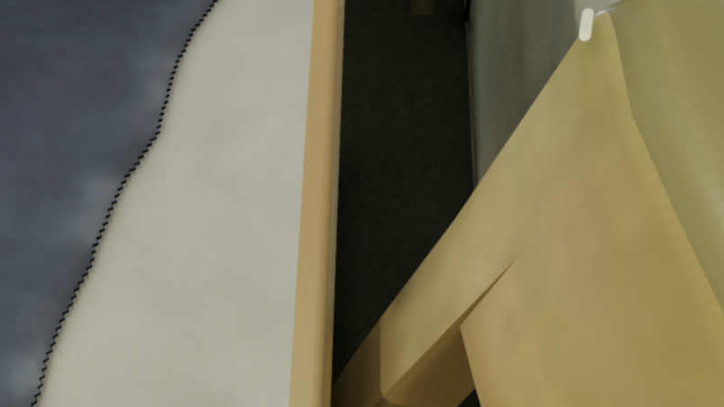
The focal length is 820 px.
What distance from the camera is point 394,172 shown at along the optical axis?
3.948ft

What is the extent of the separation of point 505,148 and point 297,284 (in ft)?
0.341

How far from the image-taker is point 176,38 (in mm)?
338

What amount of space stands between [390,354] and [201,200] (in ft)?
0.293

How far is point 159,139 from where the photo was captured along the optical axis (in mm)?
315

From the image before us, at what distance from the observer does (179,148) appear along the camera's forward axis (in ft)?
1.025

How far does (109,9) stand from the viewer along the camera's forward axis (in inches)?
13.68

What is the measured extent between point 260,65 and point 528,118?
0.164 metres

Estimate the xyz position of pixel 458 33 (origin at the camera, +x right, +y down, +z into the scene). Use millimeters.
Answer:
(157, -277, 1337)

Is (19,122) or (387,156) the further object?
(387,156)

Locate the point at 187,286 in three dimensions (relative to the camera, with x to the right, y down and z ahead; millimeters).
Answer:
(-60, 29, 282)

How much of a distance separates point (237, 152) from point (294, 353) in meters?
0.084

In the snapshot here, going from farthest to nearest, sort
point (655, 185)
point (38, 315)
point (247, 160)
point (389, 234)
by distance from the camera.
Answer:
point (389, 234), point (247, 160), point (38, 315), point (655, 185)

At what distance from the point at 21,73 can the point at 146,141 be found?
6.5 centimetres

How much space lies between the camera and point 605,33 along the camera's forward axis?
0.529ft

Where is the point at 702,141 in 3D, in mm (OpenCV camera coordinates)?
(58, -10, 139)

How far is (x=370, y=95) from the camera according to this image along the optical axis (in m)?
1.278

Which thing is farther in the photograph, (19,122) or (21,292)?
(19,122)

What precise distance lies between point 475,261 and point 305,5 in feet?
0.579

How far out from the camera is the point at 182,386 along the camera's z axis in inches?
10.40

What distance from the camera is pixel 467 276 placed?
0.216m

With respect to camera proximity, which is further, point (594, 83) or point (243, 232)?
point (243, 232)

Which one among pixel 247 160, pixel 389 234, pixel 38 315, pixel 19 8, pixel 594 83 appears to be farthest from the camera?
pixel 389 234
